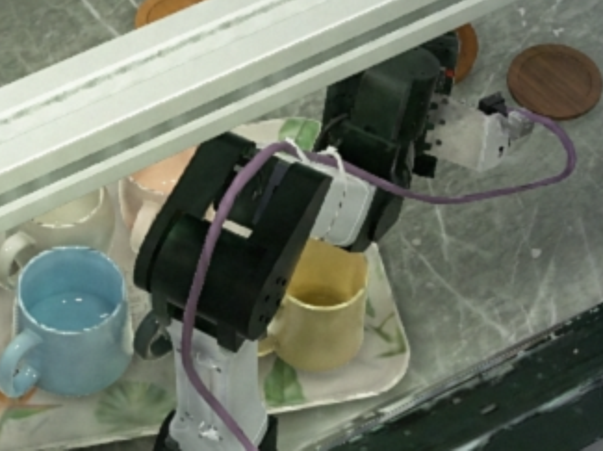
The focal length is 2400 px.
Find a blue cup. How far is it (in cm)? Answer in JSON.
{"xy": [76, 314], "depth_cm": 207.8}
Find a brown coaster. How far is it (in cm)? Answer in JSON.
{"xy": [570, 77], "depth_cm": 227.7}
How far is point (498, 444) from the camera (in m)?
2.018
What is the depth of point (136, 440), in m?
2.016
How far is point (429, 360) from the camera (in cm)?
207.5
